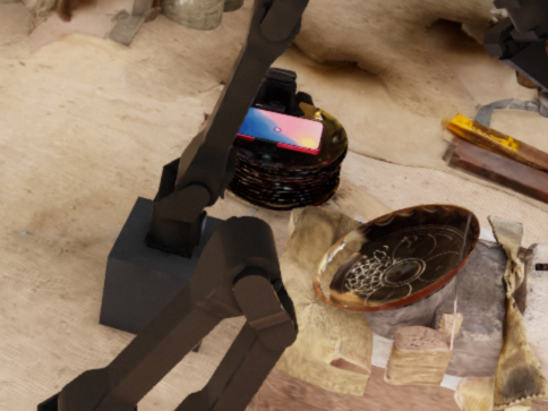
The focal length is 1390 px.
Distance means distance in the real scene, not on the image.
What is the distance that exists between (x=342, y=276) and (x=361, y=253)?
0.046 meters

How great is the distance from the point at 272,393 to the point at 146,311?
0.945 ft

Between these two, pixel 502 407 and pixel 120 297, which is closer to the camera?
pixel 502 407

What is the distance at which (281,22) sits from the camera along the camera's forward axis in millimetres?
1585

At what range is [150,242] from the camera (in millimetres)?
1810

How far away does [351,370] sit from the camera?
1525 millimetres

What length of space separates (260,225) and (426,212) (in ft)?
1.352

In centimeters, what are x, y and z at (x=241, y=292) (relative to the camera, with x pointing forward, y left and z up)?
(127.1, 3.0, -8.0)

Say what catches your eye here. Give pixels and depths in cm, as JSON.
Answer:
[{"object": "mobile phone", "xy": [285, 128], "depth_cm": 212.0}, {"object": "dark engraved round dish", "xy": [408, 239], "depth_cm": 166.3}, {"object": "twisted cloth strip", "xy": [519, 376], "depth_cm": 148.7}]

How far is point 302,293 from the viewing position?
157.3cm

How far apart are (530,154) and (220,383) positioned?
114.6cm

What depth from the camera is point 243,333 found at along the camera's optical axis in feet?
4.501

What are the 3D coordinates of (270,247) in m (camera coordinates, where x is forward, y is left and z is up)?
(1.285, 0.004, -0.039)

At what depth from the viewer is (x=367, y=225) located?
1.686m

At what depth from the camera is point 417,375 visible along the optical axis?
4.998 ft

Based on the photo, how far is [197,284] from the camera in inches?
51.69

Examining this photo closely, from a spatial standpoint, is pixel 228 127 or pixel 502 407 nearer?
pixel 502 407

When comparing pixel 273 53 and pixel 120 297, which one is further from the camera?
pixel 120 297
